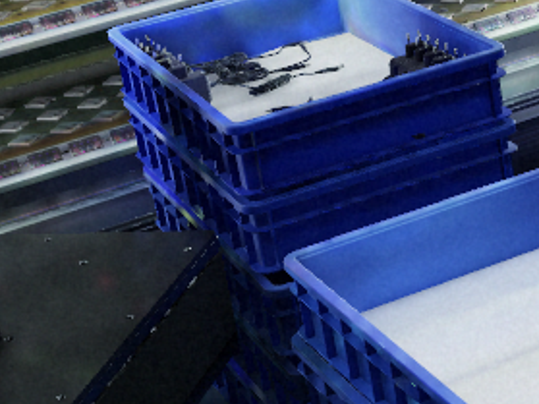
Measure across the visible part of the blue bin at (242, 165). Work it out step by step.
Actual size ~ 53.5 cm
Edges: (154, 119), (480, 34)
Size in the image = sqrt((480 - 154)**2 + (119 - 34)**2) = 337 px
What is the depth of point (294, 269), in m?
2.100
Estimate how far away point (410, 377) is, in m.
1.828
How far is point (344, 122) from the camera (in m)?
2.338
